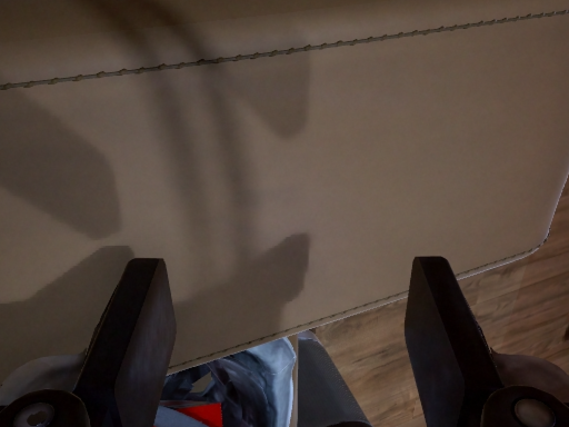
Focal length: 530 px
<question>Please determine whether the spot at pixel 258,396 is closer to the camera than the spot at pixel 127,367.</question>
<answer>No.</answer>
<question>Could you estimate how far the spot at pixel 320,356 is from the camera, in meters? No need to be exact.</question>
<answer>1.18 m.</answer>
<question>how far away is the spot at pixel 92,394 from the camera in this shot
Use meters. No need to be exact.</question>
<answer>0.08 m.</answer>
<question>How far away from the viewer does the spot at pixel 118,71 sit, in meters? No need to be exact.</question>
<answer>0.11 m.</answer>
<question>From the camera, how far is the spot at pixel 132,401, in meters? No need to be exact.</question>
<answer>0.08 m.</answer>
